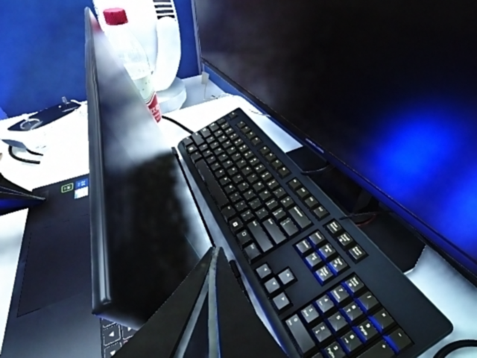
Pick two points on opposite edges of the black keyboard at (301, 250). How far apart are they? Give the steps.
Real span: about 15.1 cm
Edges: (255, 296), (342, 211)
Apparent span = sqrt((342 - 255)^2 + (296 - 211)^2) = 122 px
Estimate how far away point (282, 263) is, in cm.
31.2
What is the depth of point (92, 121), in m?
0.123
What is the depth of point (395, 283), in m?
0.268
